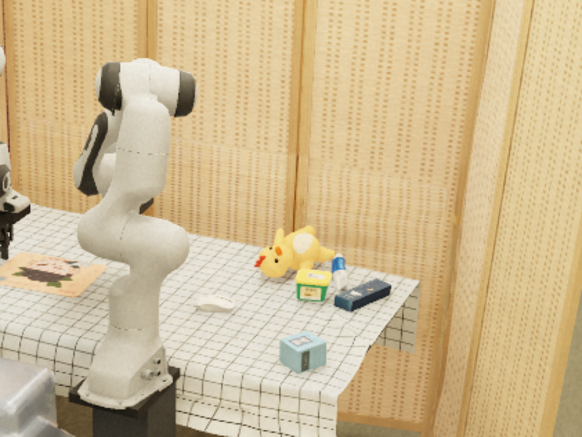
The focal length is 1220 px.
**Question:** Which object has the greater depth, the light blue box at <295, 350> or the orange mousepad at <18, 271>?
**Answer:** When the light blue box at <295, 350> and the orange mousepad at <18, 271> are compared by camera distance, the farther is the orange mousepad.

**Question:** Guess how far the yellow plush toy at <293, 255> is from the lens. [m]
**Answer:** The image puts the yellow plush toy at <293, 255> at a depth of 3.32 m.

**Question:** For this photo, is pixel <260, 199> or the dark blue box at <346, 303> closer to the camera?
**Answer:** Of pixel <260, 199> and the dark blue box at <346, 303>, the camera is closer to the dark blue box at <346, 303>.

